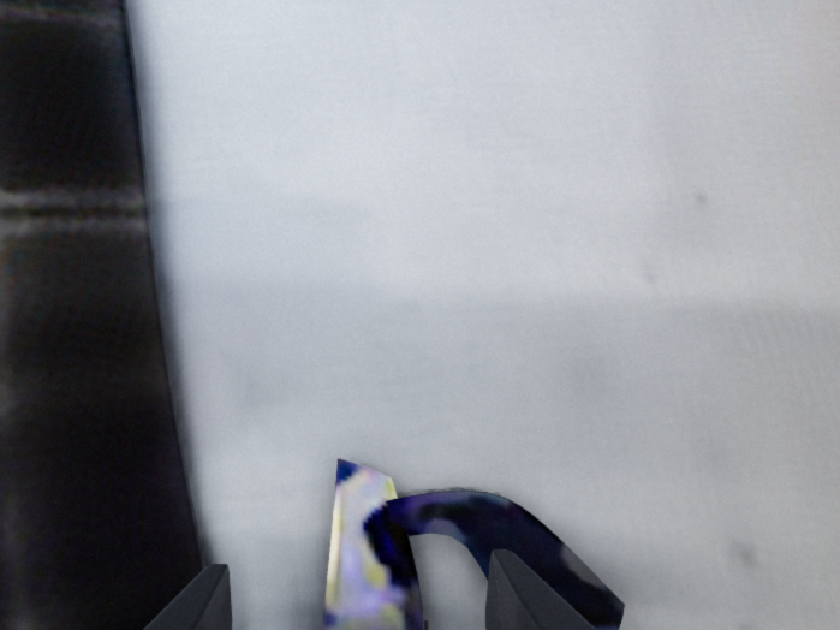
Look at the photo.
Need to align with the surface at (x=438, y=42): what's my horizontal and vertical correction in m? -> Right 0.019 m, then up 0.081 m.
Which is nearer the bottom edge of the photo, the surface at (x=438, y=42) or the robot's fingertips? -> The robot's fingertips.
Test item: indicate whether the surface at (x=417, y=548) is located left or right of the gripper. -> Right.
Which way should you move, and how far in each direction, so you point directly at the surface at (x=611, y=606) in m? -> Right 0.045 m, then down 0.015 m.
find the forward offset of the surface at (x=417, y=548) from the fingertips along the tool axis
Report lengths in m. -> Roughly 0.020 m.
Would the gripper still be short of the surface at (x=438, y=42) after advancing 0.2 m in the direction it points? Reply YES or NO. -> NO.
